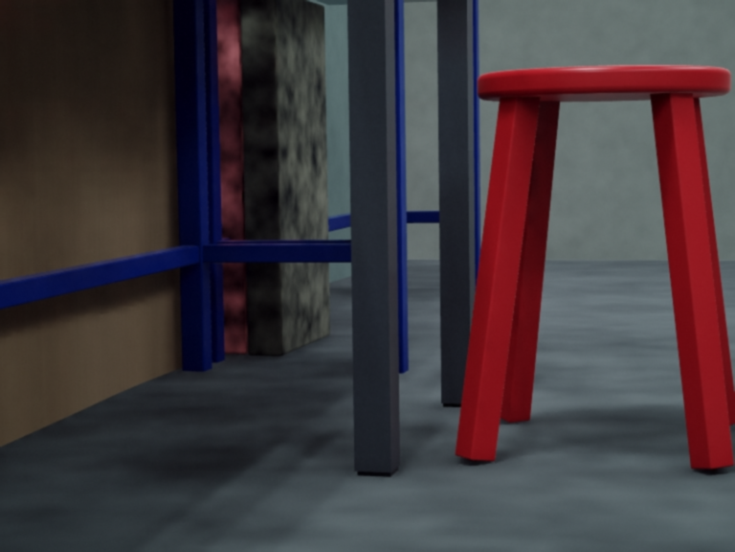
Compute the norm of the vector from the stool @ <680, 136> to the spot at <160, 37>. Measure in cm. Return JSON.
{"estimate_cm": 107}
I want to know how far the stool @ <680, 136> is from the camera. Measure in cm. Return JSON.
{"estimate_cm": 167}
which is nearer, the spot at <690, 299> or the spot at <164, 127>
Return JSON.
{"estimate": "spot at <690, 299>"}
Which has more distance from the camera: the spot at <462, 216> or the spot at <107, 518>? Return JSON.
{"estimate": "spot at <462, 216>"}
